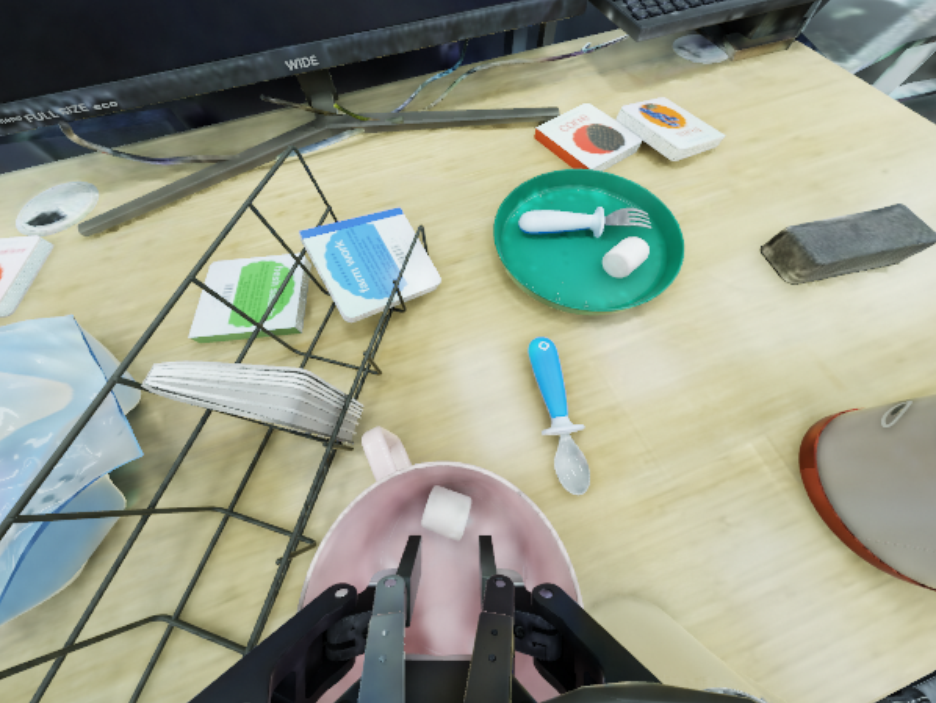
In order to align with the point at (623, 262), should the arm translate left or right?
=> Right!
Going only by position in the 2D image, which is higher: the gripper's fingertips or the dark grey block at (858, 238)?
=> In the 2D image, the dark grey block at (858, 238) appears higher than the gripper's fingertips.
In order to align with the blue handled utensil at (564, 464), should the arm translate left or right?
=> Right!
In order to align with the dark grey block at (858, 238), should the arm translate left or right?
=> Right!
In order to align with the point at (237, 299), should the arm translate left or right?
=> Left!
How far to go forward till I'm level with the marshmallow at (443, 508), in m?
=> I'd say 0.023 meters.
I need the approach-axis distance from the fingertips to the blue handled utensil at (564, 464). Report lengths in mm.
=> 58 millimeters ahead.
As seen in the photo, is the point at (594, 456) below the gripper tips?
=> No.
